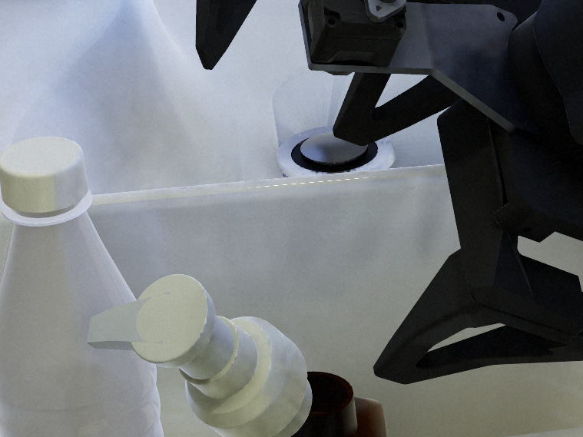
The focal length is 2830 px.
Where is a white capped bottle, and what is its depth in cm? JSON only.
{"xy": [38, 185], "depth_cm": 97.9}
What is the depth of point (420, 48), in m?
0.854
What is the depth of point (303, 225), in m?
1.161
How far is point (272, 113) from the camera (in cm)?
146.4
